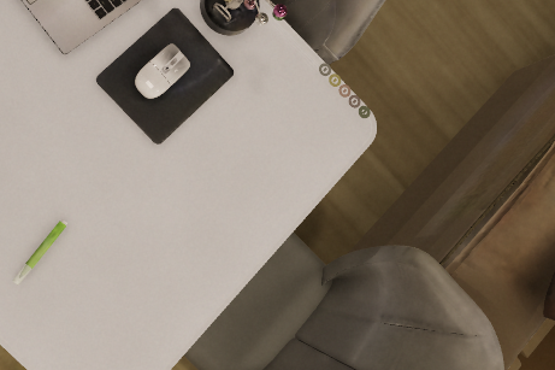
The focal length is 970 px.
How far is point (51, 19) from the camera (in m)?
1.638
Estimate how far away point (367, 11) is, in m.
1.757
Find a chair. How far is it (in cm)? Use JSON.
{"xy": [346, 358], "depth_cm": 189.0}
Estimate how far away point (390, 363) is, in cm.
181.6
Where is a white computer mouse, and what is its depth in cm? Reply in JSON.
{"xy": [158, 77], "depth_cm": 165.7}
